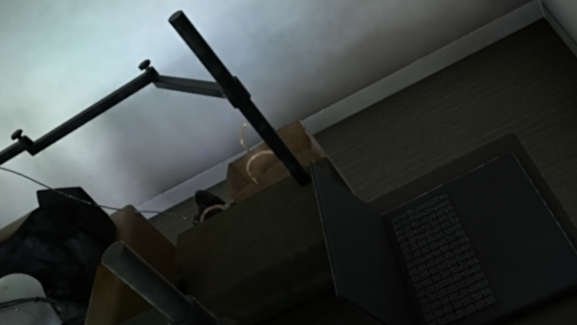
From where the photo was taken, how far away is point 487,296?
1134 mm

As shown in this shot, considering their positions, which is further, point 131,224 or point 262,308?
point 131,224

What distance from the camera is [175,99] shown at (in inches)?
115.16

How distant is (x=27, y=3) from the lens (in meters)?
2.60

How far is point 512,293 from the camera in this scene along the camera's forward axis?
3.648ft

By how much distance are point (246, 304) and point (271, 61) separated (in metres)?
1.64

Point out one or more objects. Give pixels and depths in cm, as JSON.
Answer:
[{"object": "laptop", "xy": [476, 222], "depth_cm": 125.8}]

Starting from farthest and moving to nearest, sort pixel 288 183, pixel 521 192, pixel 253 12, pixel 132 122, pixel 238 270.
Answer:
1. pixel 132 122
2. pixel 253 12
3. pixel 288 183
4. pixel 238 270
5. pixel 521 192

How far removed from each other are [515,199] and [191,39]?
0.70 m

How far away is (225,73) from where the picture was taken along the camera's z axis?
1.24 m

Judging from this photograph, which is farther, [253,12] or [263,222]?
[253,12]

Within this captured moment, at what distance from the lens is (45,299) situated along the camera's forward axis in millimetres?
1202

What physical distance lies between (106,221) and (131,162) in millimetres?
1097

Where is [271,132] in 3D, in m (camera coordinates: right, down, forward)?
(-0.035, -0.064, 1.331)

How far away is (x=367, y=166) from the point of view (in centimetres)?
271.3

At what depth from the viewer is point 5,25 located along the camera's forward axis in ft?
8.70

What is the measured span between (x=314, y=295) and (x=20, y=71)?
6.540ft

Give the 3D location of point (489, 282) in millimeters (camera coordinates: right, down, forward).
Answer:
(366, 217, 1151)
